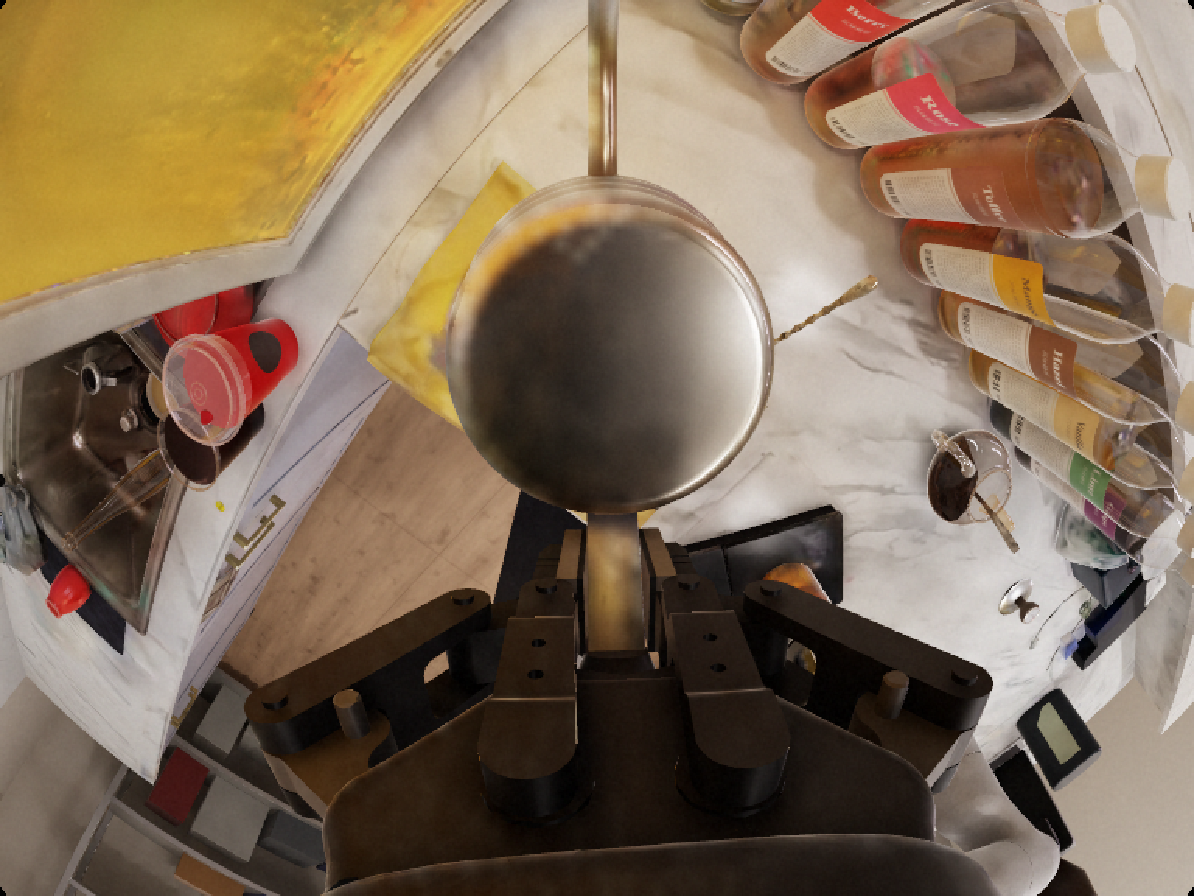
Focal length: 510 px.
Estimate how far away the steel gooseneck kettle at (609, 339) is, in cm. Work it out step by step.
Physical size ≈ 8.3 cm
Endpoints: (457, 413), (750, 272)
Size in the image = √((750 − 457)² + (413 − 272)²) = 325 px
Depth = focal length × physical size / size in the image = 510 × 8.3 / 325 = 13.0 cm
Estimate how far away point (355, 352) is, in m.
0.622
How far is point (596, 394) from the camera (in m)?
0.128
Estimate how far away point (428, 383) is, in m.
0.435
